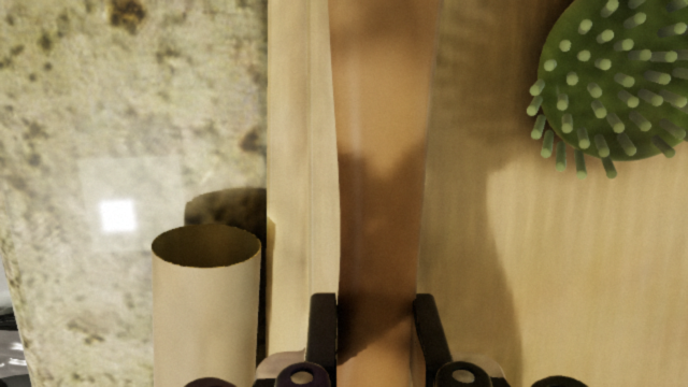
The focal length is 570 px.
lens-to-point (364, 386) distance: 17 cm
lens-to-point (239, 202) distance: 28 cm
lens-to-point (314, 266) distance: 25 cm
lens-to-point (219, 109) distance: 26 cm
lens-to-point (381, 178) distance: 15 cm
